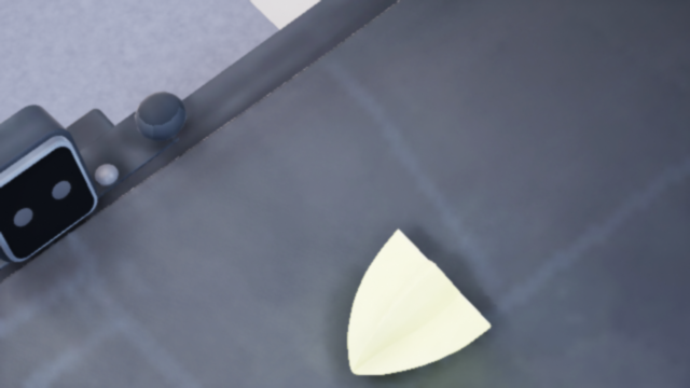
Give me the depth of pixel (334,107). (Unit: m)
about 0.689 m

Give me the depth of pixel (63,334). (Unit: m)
about 0.646 m

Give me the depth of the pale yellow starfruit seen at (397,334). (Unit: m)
about 0.610 m

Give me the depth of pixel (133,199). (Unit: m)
about 0.672 m

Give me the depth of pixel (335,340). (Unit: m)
about 0.640 m

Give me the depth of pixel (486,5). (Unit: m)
about 0.710 m

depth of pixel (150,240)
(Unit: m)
about 0.664 m

